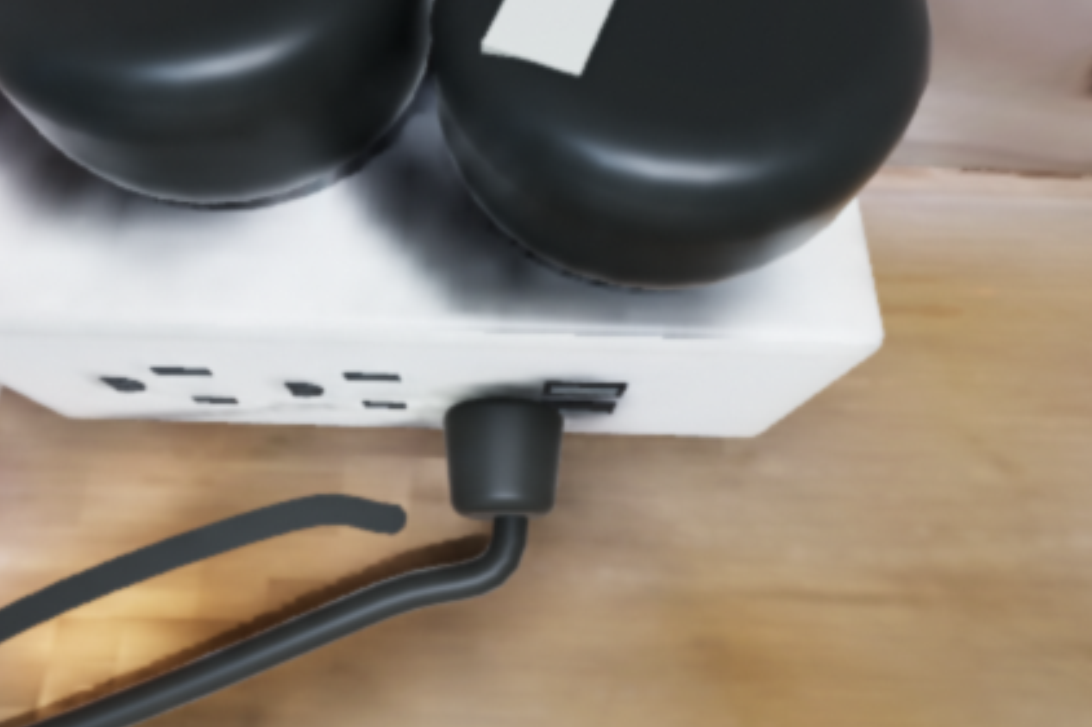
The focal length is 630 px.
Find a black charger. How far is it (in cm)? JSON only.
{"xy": [720, 65], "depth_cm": 6.6}
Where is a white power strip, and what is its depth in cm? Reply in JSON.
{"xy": [348, 303], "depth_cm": 8.4}
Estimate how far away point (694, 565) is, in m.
0.12
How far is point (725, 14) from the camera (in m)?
0.07
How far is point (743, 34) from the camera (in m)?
0.07
